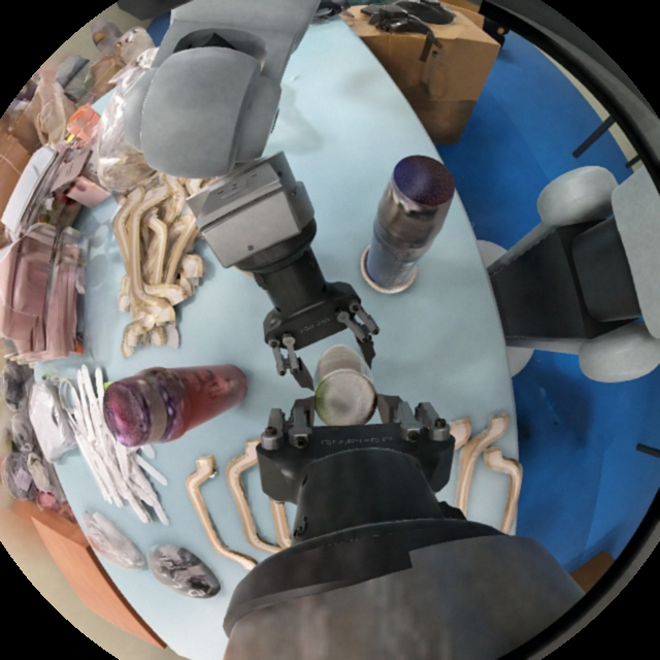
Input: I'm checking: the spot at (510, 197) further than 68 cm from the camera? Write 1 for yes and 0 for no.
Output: 1
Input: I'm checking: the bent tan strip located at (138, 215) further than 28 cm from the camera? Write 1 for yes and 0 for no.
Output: 1
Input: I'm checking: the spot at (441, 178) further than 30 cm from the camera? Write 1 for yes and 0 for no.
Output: 0
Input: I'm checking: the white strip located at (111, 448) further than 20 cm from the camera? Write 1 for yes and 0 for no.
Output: 1
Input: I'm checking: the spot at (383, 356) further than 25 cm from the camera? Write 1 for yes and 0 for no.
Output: 1
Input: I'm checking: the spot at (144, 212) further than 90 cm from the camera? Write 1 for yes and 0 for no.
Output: 0
